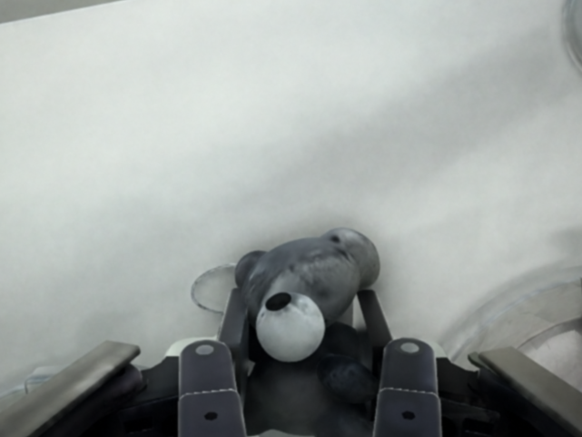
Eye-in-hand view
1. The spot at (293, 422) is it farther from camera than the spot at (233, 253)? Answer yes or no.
No.
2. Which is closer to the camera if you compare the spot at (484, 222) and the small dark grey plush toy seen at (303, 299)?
small dark grey plush toy seen at (303, 299)
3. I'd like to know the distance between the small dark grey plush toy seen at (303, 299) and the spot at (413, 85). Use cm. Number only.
8.1
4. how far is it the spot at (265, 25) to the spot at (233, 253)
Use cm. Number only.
7.3
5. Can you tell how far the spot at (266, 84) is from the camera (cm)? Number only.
18.6
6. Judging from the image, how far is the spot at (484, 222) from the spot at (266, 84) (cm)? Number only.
8.4
